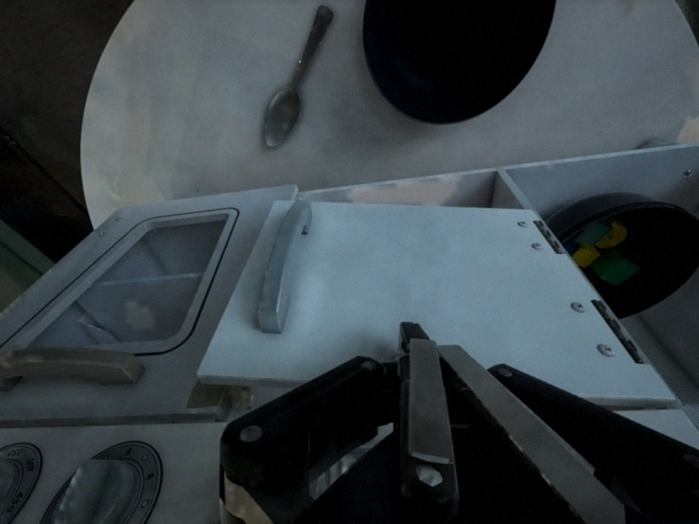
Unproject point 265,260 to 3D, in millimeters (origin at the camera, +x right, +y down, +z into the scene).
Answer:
(-61, -1, 235)

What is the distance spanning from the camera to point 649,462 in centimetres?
7.9

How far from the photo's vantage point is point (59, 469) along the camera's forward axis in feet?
0.592

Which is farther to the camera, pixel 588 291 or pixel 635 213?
pixel 635 213

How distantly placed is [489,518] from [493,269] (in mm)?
190

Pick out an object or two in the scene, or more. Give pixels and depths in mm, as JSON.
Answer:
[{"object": "spoon", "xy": [276, 117], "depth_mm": 420}, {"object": "black bowl", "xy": [557, 223], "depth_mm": 371}, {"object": "green block", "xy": [614, 261], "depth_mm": 401}]

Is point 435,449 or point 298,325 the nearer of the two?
point 435,449

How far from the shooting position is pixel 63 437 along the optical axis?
0.195 meters

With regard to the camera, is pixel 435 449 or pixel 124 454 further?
pixel 124 454

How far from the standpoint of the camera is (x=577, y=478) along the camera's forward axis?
2.47 inches

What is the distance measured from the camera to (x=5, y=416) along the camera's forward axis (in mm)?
211

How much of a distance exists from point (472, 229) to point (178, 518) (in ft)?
0.867

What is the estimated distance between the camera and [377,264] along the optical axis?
0.768 ft

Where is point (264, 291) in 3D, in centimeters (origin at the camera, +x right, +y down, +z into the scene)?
(-4.8, 1.7, 18.1)

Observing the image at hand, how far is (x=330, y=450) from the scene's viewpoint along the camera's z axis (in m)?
0.100

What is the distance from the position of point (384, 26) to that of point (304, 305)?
1.051ft

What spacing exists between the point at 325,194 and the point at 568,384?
32.0 centimetres

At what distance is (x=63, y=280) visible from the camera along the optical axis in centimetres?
32.5
